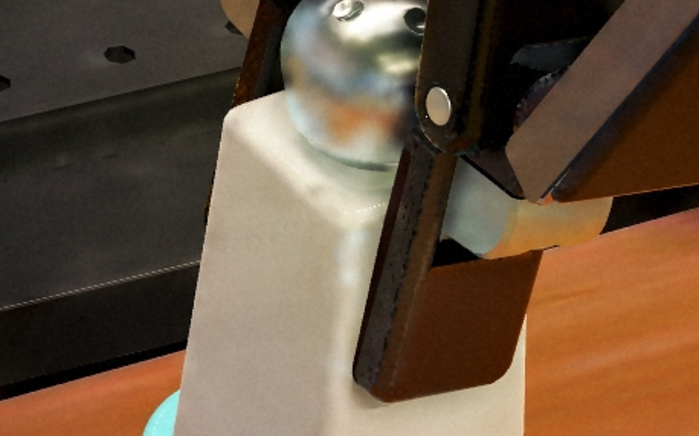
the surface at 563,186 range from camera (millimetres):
528
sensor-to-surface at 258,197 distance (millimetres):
573
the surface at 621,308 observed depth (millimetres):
809
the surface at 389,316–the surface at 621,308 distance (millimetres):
249
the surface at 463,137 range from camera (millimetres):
544
